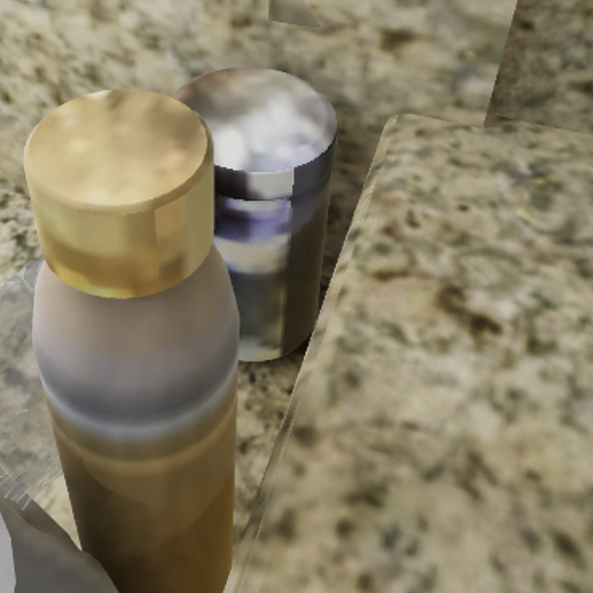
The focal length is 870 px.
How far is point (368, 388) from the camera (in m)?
0.273
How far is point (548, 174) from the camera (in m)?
0.345
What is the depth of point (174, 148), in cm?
19.1
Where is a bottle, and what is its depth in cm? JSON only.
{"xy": [139, 515], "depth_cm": 25.3}
